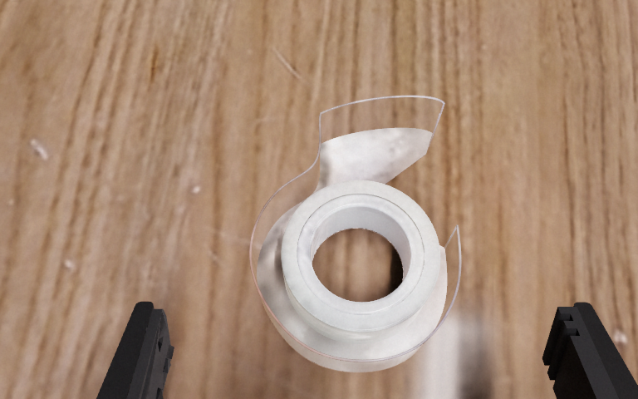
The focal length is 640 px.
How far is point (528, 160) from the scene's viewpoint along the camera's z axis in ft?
0.69

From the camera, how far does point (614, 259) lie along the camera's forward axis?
0.647 ft

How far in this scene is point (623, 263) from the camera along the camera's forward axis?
7.74 inches

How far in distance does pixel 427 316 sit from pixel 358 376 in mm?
27

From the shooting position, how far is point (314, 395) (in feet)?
0.59

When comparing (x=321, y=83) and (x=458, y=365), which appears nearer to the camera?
(x=458, y=365)

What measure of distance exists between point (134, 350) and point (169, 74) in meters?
0.13

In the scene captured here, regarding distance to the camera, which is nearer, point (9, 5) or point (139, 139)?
point (139, 139)

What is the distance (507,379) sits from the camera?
183 millimetres

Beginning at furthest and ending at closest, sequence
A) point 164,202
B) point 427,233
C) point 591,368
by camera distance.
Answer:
1. point 164,202
2. point 427,233
3. point 591,368

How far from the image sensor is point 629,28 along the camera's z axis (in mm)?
232

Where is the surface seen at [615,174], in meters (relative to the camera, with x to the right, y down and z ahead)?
(0.097, -0.008, 0.209)

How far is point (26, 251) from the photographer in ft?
0.65

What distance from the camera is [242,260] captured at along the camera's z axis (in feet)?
0.65

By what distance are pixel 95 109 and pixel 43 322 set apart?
7.4 centimetres

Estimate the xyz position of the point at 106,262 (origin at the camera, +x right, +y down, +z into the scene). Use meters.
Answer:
(-0.065, 0.019, 0.197)

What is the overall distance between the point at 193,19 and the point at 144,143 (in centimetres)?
5.3
